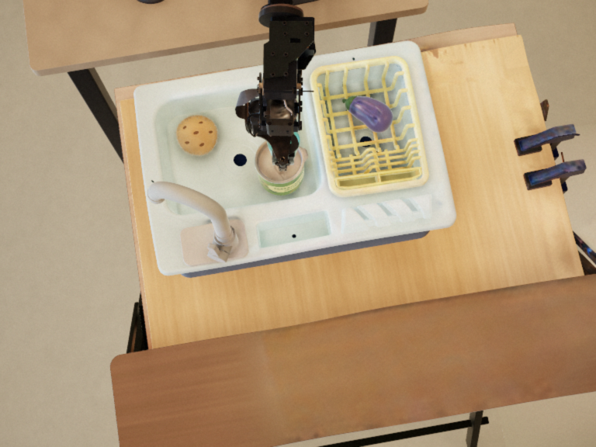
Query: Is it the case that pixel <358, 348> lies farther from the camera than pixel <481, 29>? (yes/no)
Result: no
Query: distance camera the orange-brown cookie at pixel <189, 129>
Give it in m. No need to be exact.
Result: about 1.2 meters
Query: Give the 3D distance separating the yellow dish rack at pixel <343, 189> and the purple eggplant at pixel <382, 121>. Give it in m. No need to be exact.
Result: about 0.1 meters
